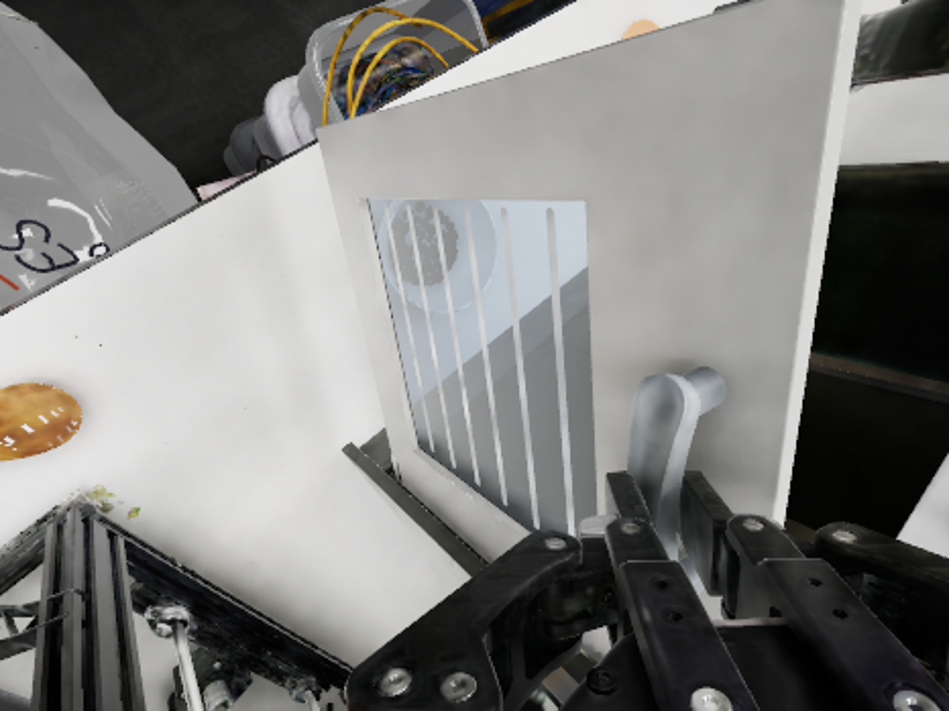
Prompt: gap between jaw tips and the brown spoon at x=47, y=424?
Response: The gap is 42.2 centimetres.

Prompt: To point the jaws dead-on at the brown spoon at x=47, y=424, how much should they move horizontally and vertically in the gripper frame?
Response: Move the gripper 37.9 centimetres left and 3.1 centimetres down.

